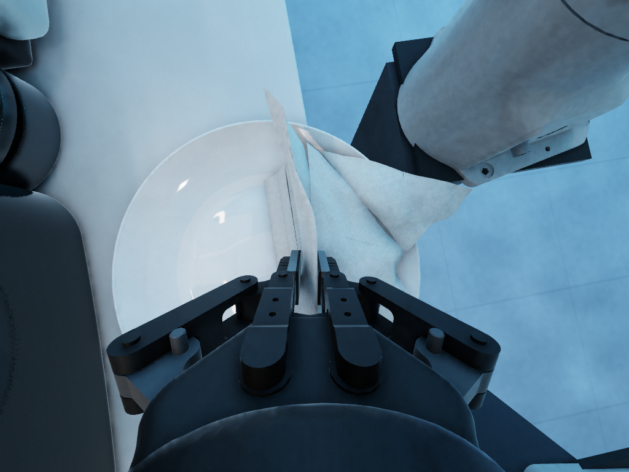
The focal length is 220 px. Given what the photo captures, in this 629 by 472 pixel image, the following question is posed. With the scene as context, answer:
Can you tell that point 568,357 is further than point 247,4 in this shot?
Yes

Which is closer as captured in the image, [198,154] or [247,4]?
[198,154]

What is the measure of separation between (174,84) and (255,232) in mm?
172

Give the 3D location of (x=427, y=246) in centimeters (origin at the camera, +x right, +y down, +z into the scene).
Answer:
(56.0, 5.0, 109.9)

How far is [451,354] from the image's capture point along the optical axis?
7.8cm

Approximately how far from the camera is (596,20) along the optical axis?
0.113m

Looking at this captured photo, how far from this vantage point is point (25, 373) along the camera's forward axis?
0.482ft

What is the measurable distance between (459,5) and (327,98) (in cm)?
87.9

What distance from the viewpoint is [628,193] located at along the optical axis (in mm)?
1155

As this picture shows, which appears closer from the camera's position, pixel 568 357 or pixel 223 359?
pixel 223 359

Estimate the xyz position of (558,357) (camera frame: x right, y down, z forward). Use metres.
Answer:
(1.211, 0.602, 1.096)

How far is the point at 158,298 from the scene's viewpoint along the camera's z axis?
194 millimetres

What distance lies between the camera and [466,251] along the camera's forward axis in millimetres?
1105

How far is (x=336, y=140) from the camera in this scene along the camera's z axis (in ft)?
0.626

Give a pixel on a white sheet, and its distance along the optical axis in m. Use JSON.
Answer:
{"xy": [328, 220], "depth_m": 0.175}

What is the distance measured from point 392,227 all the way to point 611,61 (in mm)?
153

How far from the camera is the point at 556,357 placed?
109.6cm

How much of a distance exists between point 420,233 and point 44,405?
0.301m
